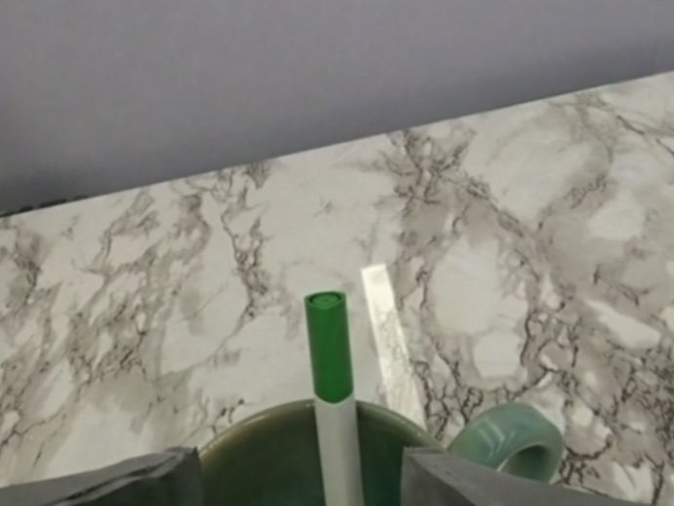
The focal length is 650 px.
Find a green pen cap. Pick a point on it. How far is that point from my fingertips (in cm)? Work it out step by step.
Where the fingertips would meet: pixel (301, 418), depth ≈ 10.4 cm
Green pen cap: pixel (326, 370), depth ≈ 18.3 cm
Ahead = object depth − fingertip depth = 18.3 − 10.4 = 7.9 cm
Right of the fingertips ≈ 0.2 cm
Down from the fingertips ≈ -0.2 cm
Straight-line distance = √(ahead² + right² + down²) = √(7.9² + 0.2² + (-0.2)²) = 7.9 cm
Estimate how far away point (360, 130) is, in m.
0.548
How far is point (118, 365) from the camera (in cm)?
36.9
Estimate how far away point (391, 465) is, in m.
0.235
